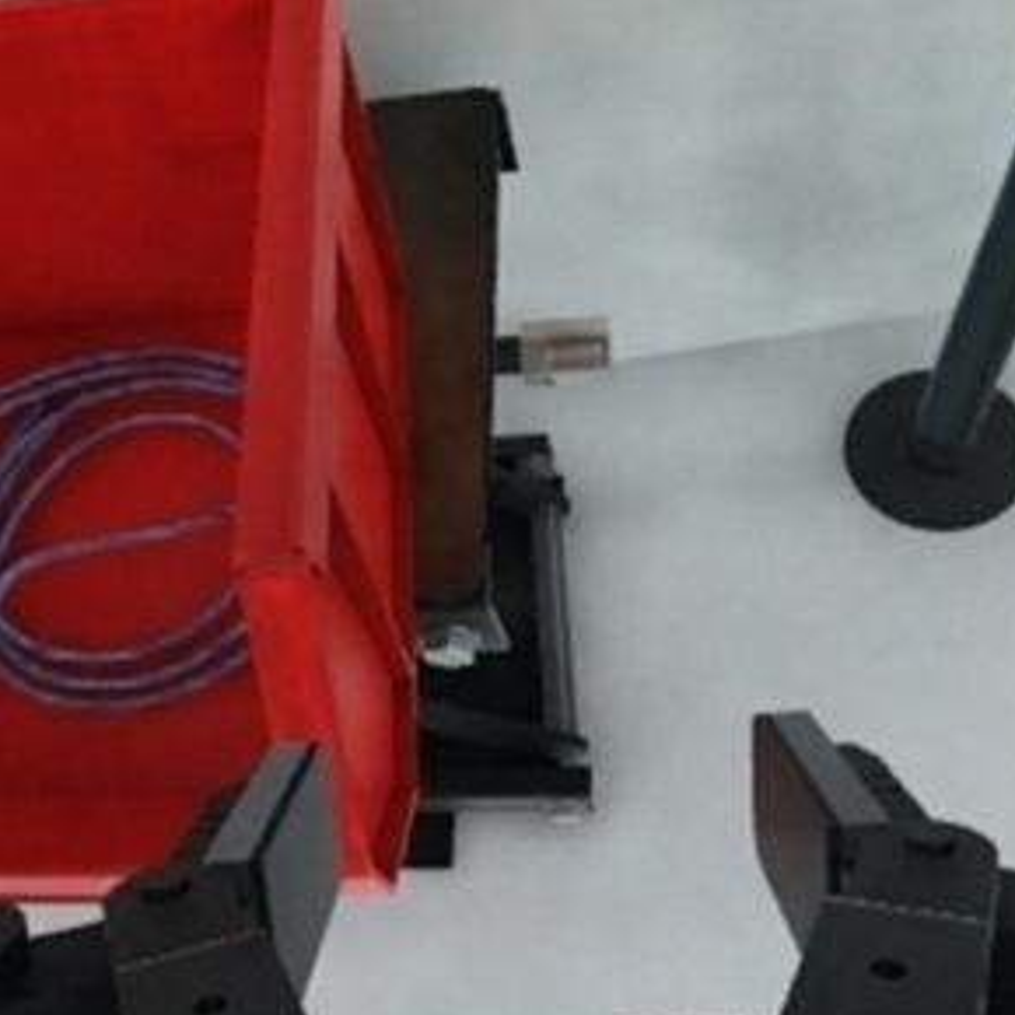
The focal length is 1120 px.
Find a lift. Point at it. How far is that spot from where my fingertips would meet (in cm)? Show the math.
Where the fingertips would meet: at (543, 799), depth: about 15.3 cm
Lift: at (481, 516), depth: about 36.2 cm
Forward = object depth - fingertip depth = 36.2 - 15.3 = 20.9 cm
Right of the fingertips: about -1.2 cm
Down from the fingertips: about -5.6 cm
Distance = sqrt(forward^2 + right^2 + down^2) = sqrt(20.9^2 + (-1.2)^2 + (-5.6)^2) = 21.7 cm
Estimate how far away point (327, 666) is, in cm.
22.6
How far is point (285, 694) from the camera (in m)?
0.231
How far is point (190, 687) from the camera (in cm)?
35.3
